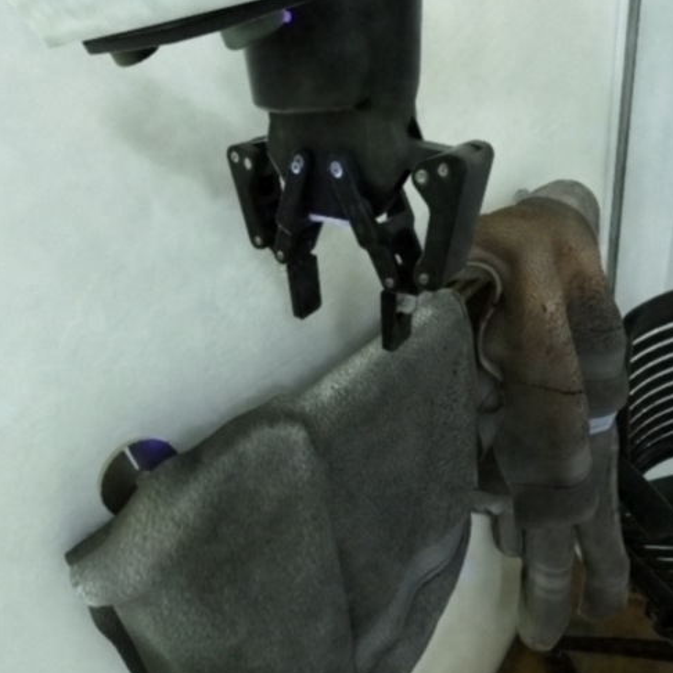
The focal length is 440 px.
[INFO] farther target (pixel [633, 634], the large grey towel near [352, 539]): Pixel [633, 634]
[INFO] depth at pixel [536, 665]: 108.6 centimetres
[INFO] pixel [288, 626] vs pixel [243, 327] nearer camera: Pixel [288, 626]
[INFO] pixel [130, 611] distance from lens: 22.5 centimetres
